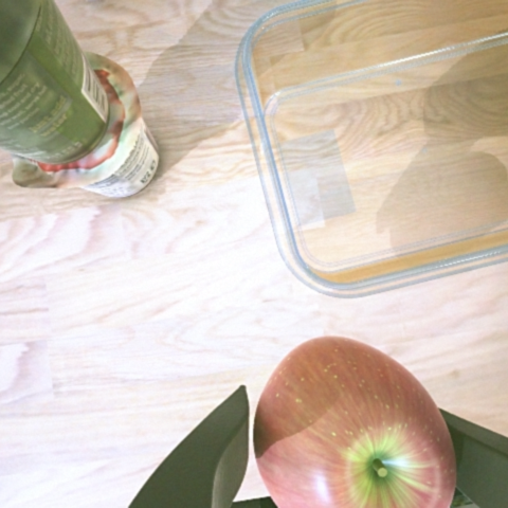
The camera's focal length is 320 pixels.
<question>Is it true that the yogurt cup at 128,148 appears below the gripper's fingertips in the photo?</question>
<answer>No.</answer>
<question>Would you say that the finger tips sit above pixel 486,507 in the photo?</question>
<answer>Yes.</answer>
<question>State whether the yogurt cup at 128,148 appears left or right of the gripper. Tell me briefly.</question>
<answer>Hmm, left.</answer>
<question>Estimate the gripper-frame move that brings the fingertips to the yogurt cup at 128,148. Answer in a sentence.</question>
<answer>Shift 11.4 cm to the left, 13.9 cm up and 5.2 cm forward.</answer>
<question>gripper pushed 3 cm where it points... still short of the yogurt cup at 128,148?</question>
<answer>yes</answer>
